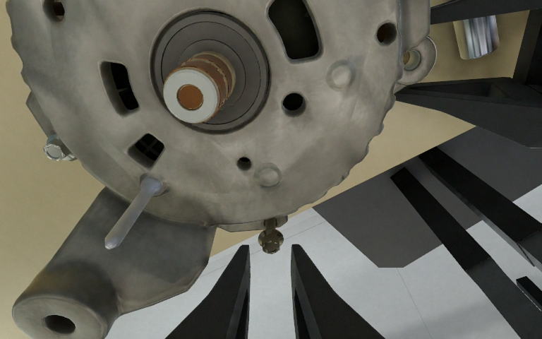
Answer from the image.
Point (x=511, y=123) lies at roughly 13 centimetres from the camera.
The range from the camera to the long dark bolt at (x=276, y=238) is 11 centimetres.
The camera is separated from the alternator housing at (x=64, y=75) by 8 centimetres.
